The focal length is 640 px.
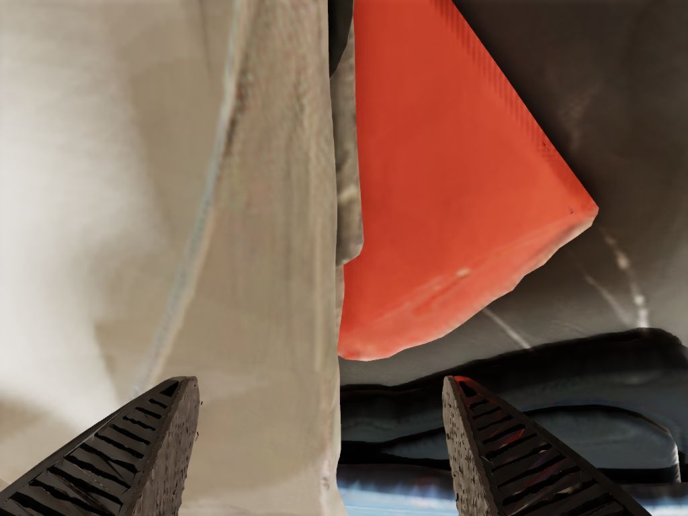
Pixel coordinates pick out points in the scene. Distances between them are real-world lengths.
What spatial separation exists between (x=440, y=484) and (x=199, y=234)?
0.601ft

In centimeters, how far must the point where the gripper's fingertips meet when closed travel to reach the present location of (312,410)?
3.1

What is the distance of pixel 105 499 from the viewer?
10.3 cm

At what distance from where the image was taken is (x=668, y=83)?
18.8 cm

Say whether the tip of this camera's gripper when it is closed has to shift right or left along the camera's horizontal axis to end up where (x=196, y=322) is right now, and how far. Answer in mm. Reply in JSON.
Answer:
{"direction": "left", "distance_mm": 31}

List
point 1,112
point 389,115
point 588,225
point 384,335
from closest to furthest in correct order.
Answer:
point 1,112 → point 389,115 → point 588,225 → point 384,335

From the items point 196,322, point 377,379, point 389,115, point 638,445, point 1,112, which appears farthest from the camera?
point 377,379

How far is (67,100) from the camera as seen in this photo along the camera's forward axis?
0.127 meters

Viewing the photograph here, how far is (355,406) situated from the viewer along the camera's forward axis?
0.305 m

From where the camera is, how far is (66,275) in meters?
0.157

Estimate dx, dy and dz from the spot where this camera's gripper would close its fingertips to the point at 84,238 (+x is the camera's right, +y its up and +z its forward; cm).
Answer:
(-5.5, 3.0, 0.7)

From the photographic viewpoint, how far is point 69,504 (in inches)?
4.01

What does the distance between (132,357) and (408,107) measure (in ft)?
0.335

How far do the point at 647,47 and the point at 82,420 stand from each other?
200mm

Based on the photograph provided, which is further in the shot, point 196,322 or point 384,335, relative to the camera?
point 384,335

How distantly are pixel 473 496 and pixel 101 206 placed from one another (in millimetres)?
98

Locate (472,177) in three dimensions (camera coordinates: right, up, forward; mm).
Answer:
(40, 25, 199)

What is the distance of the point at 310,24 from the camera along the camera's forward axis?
110 mm

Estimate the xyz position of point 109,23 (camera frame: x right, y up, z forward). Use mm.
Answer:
(-43, 43, 117)

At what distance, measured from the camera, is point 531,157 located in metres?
0.195

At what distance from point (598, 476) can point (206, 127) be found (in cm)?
9.5

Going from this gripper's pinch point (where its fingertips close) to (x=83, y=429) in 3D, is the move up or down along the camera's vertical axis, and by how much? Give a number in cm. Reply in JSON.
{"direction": "down", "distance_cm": 2.8}

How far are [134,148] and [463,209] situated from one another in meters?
0.109

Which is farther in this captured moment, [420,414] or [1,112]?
[420,414]

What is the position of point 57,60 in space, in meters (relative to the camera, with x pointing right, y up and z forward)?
(-0.055, 0.038, 0.122)

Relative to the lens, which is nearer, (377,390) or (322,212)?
(322,212)

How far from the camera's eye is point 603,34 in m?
0.181
